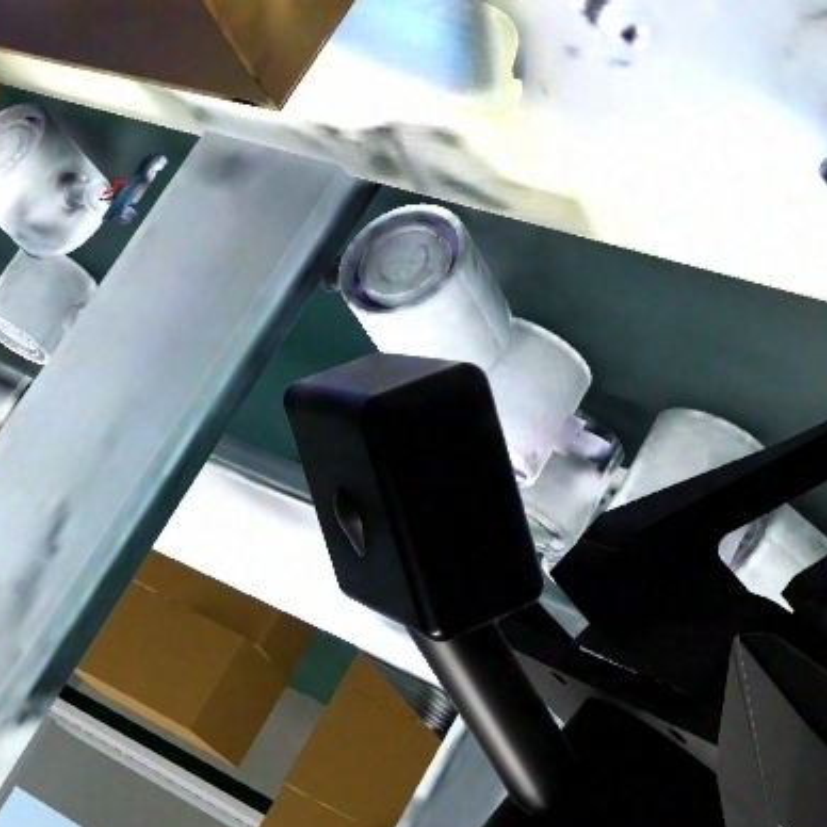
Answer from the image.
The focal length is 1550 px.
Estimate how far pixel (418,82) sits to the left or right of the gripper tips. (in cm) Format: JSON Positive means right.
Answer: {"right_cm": 3.1}
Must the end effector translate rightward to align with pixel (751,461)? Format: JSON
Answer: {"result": true}
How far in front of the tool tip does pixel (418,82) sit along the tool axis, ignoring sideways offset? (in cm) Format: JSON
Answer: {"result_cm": 35.5}
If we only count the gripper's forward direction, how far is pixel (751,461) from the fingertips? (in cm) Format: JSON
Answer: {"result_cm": 17.8}
